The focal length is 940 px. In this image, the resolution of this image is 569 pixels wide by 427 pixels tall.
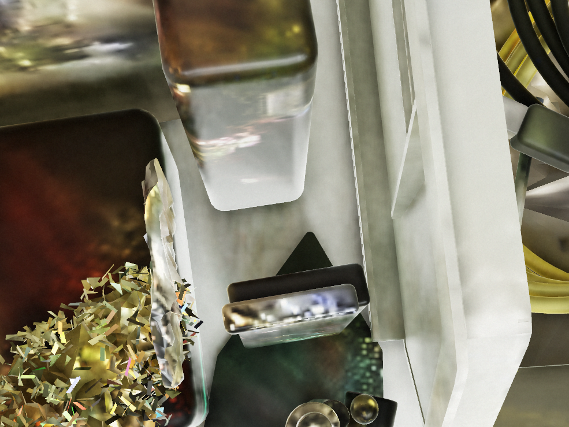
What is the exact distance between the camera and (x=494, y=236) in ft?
0.677

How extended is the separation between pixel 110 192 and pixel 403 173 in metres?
0.094

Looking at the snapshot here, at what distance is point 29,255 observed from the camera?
29.9 cm

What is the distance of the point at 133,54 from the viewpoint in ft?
1.014

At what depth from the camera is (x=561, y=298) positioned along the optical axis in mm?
295

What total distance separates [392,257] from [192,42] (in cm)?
17.4

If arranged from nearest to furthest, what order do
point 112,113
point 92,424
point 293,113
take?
point 92,424 → point 293,113 → point 112,113

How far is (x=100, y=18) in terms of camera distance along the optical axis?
0.277 metres

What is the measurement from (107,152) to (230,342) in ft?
0.331

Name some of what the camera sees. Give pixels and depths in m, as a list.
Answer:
- gold tinsel [63, 393]: 0.232 m
- rectangular block [255, 157]: 0.299 m

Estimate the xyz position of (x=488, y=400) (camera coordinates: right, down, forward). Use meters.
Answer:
(0.051, 0.046, 0.233)

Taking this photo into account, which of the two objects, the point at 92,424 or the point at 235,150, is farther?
the point at 235,150

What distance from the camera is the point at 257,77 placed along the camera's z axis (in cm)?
22.6

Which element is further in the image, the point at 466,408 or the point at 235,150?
the point at 235,150

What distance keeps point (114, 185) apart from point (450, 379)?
0.142 m

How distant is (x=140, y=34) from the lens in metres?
0.295

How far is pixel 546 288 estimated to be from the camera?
0.982 ft

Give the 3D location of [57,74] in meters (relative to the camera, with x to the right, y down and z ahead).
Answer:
(-0.076, -0.046, 0.314)
